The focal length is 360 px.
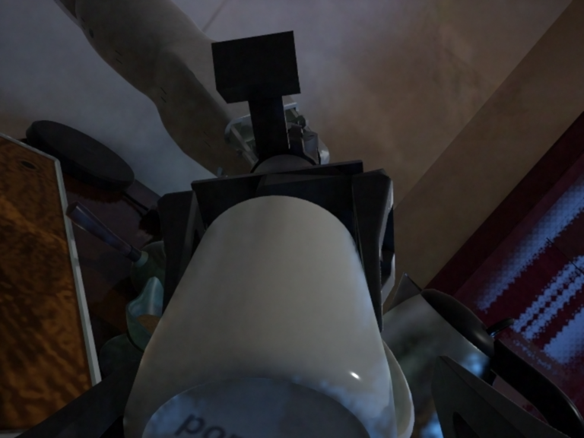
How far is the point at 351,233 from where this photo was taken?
0.745ft

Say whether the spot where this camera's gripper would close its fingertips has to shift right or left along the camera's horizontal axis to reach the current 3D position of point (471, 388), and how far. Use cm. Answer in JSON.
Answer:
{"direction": "right", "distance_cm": 4.4}

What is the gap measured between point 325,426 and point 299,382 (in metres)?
0.018

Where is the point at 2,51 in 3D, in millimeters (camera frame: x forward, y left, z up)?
(627, 501, 290)

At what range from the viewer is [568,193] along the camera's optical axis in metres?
0.501

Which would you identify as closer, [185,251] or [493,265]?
[185,251]

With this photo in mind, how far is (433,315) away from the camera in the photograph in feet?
1.114

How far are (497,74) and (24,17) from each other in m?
0.897

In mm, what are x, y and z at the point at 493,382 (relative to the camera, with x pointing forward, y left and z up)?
(333, -185, -150)

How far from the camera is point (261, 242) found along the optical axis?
117 mm

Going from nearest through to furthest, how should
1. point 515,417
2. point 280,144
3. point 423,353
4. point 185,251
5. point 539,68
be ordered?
point 515,417 → point 185,251 → point 280,144 → point 423,353 → point 539,68

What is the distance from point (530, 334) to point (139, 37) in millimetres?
660

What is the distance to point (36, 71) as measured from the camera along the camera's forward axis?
2.106 ft

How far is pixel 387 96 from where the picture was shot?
0.737 m

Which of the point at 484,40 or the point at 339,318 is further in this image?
the point at 484,40

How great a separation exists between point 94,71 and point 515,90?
793 millimetres

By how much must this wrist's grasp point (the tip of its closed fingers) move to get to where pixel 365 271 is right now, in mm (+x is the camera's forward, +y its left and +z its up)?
(32, -31, 27)

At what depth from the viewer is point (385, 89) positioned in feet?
2.405

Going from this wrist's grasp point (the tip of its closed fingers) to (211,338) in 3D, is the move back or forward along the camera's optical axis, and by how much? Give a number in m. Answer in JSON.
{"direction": "back", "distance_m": 0.029}

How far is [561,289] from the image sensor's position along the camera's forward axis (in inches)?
21.37

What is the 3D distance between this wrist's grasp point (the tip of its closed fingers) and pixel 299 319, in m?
0.034

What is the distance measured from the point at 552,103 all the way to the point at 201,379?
0.719 metres

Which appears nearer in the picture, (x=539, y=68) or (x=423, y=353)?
(x=423, y=353)

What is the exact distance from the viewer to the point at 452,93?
2.473 ft

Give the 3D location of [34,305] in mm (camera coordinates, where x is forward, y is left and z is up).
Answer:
(253, 179, -60)

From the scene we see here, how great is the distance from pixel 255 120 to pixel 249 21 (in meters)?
0.549

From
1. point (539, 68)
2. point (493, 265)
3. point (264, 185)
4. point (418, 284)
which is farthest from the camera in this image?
point (539, 68)
